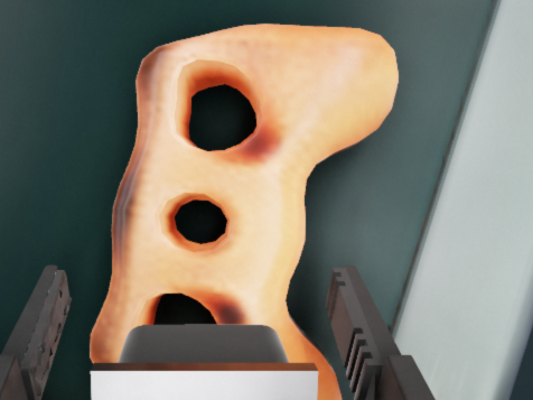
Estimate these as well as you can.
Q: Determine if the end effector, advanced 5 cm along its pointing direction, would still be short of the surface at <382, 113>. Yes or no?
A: no
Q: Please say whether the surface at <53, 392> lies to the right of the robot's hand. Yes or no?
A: no
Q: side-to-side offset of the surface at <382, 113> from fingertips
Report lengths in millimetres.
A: 57 mm to the right
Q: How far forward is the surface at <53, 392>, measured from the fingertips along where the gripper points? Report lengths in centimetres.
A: 0.8 cm
